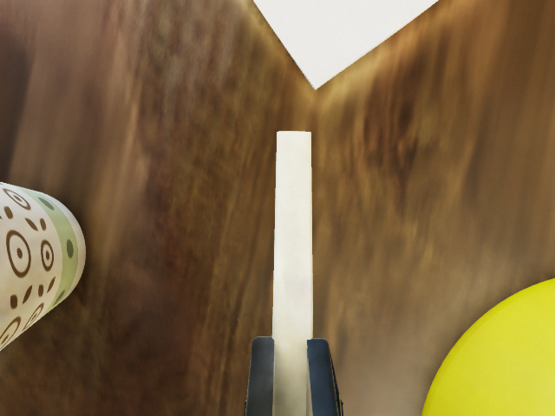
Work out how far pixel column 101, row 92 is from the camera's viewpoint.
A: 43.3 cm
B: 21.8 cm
B
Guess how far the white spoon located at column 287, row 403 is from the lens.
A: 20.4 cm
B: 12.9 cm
B
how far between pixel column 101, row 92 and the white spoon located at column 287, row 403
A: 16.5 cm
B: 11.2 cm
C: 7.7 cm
A
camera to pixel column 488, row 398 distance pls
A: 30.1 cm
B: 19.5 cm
B
